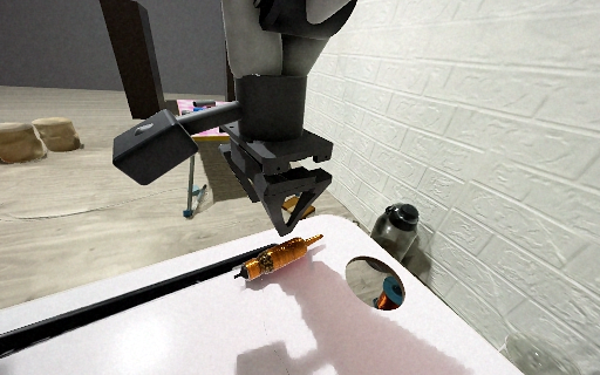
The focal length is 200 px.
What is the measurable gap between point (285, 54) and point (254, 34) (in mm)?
30

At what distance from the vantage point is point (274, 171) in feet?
0.462

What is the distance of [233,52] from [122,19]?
5.865ft

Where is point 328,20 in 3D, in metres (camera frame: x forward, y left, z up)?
(0.113, -0.016, 0.094)

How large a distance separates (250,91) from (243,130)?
0.102 ft

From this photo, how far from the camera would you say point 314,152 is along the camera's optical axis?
0.155m

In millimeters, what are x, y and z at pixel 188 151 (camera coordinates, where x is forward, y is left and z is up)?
(130, 72, 23)

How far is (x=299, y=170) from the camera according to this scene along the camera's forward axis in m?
0.170

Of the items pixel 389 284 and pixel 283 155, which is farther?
pixel 389 284

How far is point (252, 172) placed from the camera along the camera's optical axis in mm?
158

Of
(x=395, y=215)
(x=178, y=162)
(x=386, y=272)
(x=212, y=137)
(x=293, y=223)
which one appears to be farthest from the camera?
(x=212, y=137)

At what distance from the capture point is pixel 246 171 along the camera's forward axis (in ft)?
0.541

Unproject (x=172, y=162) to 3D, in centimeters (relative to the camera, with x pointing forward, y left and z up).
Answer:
(12.7, 8.0, 1.6)

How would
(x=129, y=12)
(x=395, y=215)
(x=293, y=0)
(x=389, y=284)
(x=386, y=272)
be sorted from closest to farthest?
1. (x=293, y=0)
2. (x=389, y=284)
3. (x=395, y=215)
4. (x=386, y=272)
5. (x=129, y=12)

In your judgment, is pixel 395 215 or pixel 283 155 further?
pixel 395 215

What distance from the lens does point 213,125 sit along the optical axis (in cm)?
14.5

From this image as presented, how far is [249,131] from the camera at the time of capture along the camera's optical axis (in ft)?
0.517

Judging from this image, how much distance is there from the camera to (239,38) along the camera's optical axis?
11.7 centimetres

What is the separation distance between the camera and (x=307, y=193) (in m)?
0.191

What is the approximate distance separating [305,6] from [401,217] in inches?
21.01

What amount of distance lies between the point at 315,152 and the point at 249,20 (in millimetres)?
88

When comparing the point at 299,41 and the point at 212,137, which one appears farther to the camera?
the point at 212,137

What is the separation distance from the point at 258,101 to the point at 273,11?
53 mm
